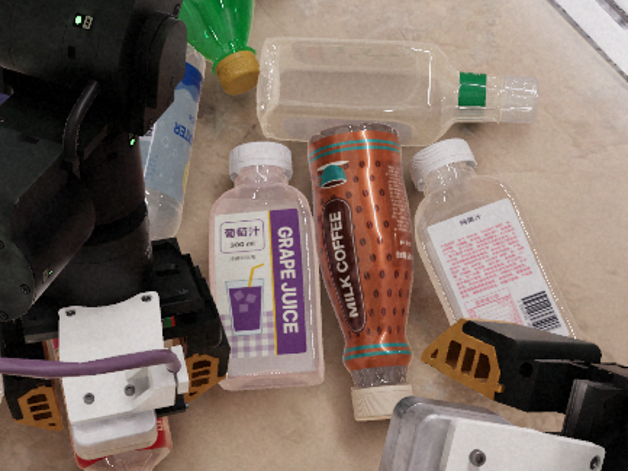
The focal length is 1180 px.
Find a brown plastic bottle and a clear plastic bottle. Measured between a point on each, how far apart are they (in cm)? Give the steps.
Brown plastic bottle: at (364, 186), depth ≈ 70.6 cm
Clear plastic bottle: at (316, 86), depth ≈ 74.5 cm
Difference across the image ≈ 6.9 cm
Depth difference = 74.5 − 70.6 = 3.9 cm
Distance = √(difference across the image² + depth difference²) = √(6.9² + 3.9²) = 7.9 cm
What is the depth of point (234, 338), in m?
0.71
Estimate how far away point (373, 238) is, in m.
0.70
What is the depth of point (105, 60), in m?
0.52
